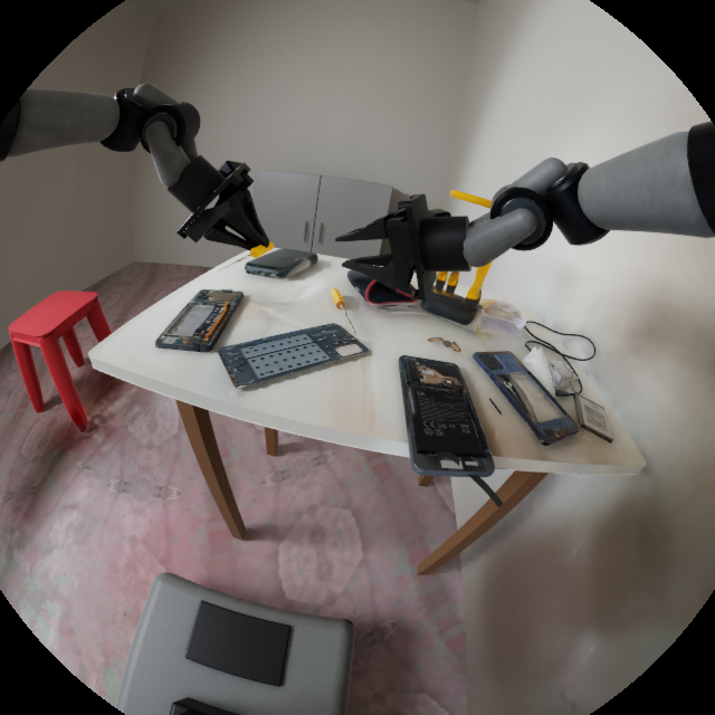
**Question:** Give the depth of the spot at (202, 598) relative to the camera. Report lengths in cm. Leave out the unit.
**Answer:** 41.4

**Question:** Can you tell how far the dark grey phone back cover at pixel (321, 351) is from the camera (cm)? Leave out the unit.
**Answer:** 32.4

**Question:** From where this photo was taken, how far away is the black open phone at pixel (435, 368) (cm)? Leave out the unit.
**Answer:** 32.2

